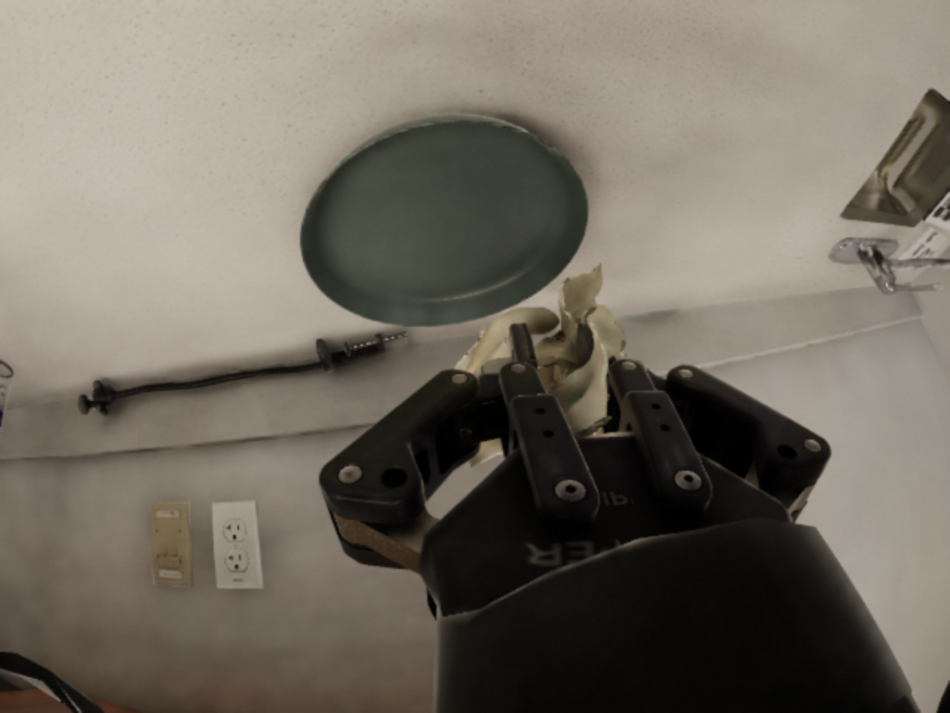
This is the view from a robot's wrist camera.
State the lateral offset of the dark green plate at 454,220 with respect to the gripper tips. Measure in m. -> Looks like 0.051 m left.
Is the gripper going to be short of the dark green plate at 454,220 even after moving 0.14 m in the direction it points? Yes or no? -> Yes.
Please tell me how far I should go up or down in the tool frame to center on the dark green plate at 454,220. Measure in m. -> 0.018 m up relative to the gripper axis.
